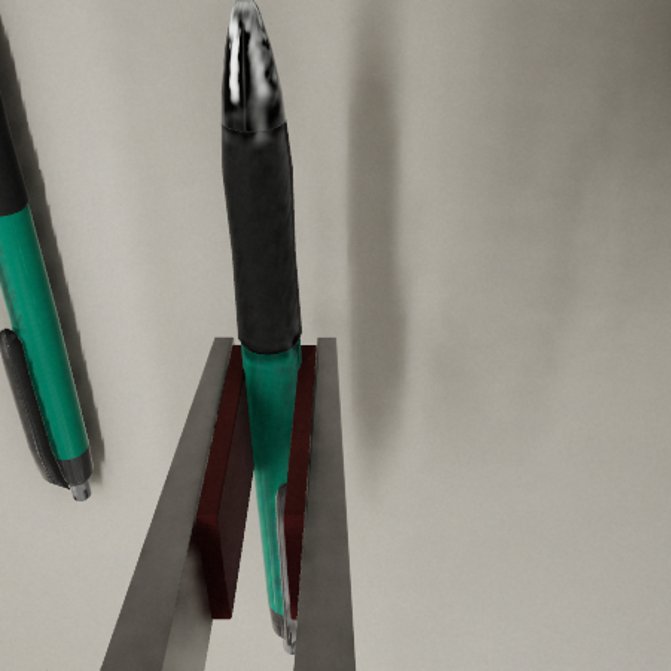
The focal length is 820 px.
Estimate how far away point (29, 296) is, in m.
0.182
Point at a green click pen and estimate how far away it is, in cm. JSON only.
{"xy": [273, 293], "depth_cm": 12.9}
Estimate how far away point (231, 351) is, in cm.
14.5
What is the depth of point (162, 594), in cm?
10.2
